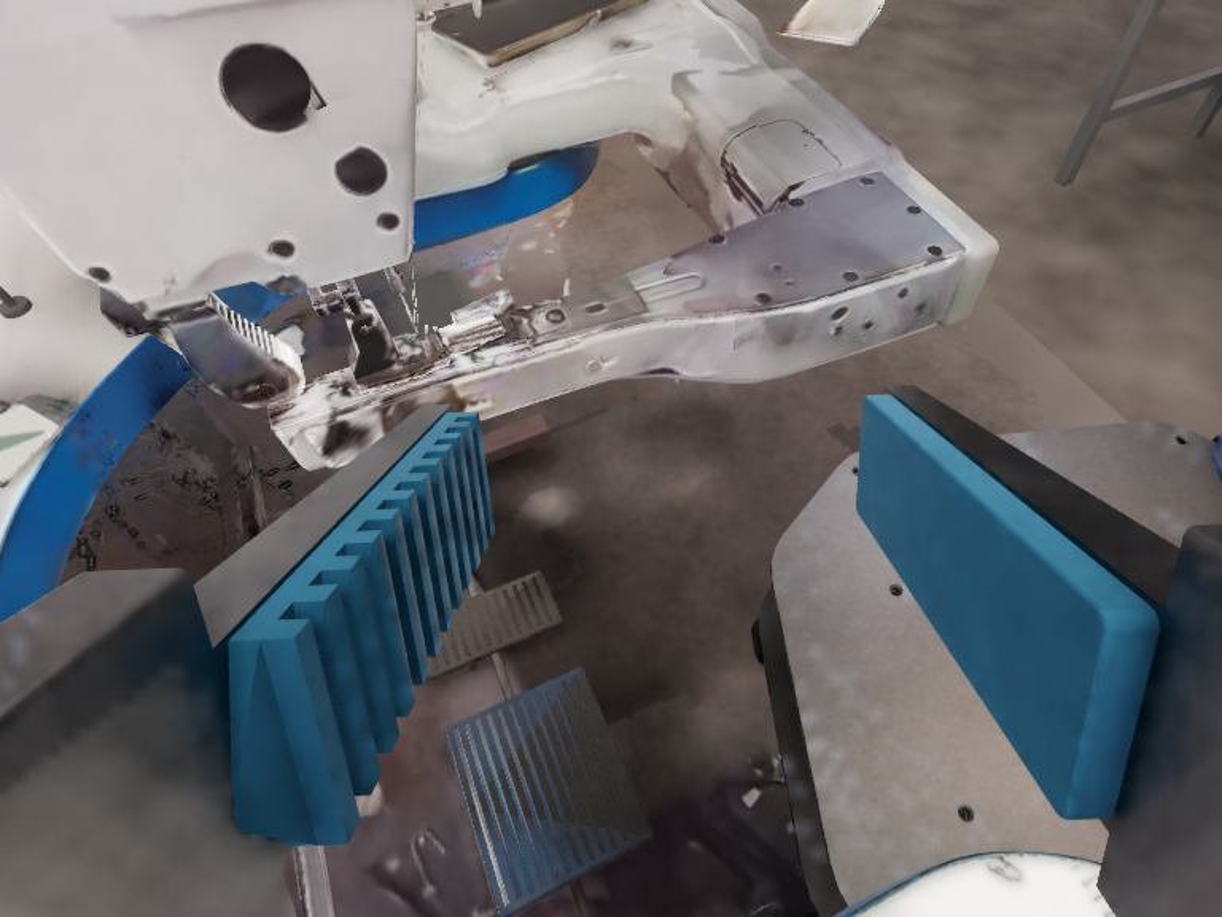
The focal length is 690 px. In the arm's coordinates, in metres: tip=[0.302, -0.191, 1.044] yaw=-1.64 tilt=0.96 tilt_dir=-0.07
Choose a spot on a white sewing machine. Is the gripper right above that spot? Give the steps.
White sewing machine: pixel (126, 161)
Going straight down, the gripper lands at: (680, 893)
Offset right in the image: about -0.146 m
Offset up in the image: about 0.132 m
Image right, in the arm's axes = (cos(yaw), sin(yaw)) = (cos(-1.64), sin(-1.64)) = (-0.069, -0.998)
Image up, in the arm's axes = (-sin(yaw), cos(yaw)) = (0.998, -0.069)
Move = offset right * image right + offset up * image up = -0.146 * (-0.069, -0.998) + 0.132 * (0.998, -0.069) = (0.142, 0.137) m
Target = tip + move = (0.302, -0.191) + (0.142, 0.137) = (0.444, -0.054) m
Length of the move = sqrt(0.142^2 + 0.137^2) = 0.197 m
Lined up (within 0.02 m)? 0.197 >= 0.02, so no
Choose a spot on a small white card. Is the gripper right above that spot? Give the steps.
Small white card: pixel (8, 440)
Going straight down, the gripper lands at: (680, 893)
Offset right in the image: about -0.328 m
Offset up in the image: about 0.168 m
Image right, in the arm's axes = (cos(yaw), sin(yaw)) = (cos(-1.64), sin(-1.64)) = (-0.069, -0.998)
Image up, in the arm's axes = (-sin(yaw), cos(yaw)) = (0.998, -0.069)
Move = offset right * image right + offset up * image up = -0.328 * (-0.069, -0.998) + 0.168 * (0.998, -0.069) = (0.190, 0.316) m
Target = tip + move = (0.302, -0.191) + (0.190, 0.316) = (0.492, 0.125) m
Length of the move = sqrt(0.190^2 + 0.316^2) = 0.369 m
Lined up (within 0.02 m)? 0.369 >= 0.02, so no
